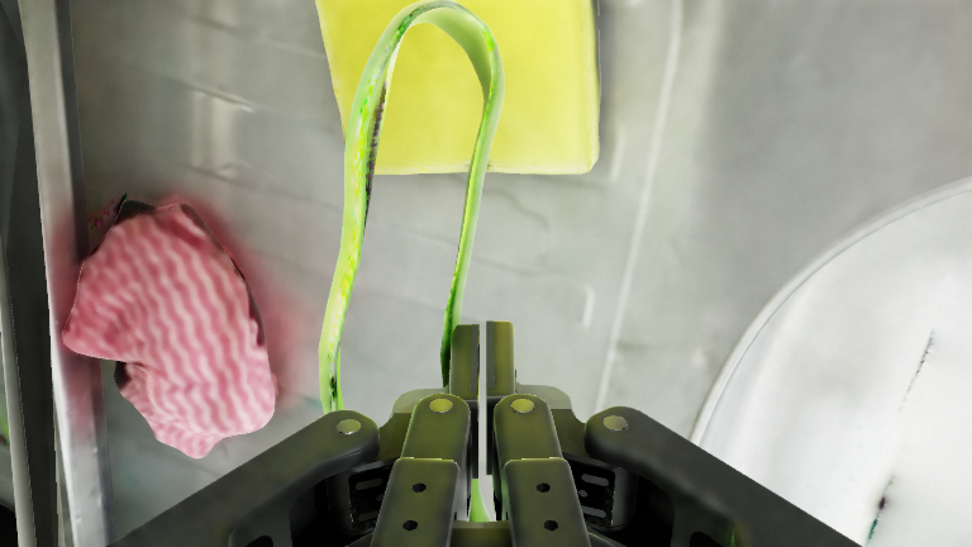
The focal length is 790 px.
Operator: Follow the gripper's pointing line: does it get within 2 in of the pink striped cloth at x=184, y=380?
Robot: No
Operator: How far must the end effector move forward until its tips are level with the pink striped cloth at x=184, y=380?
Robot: Around 8.4 cm
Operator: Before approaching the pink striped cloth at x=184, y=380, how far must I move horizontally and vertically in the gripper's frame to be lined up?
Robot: Left: 11.8 cm, then down: 6.2 cm
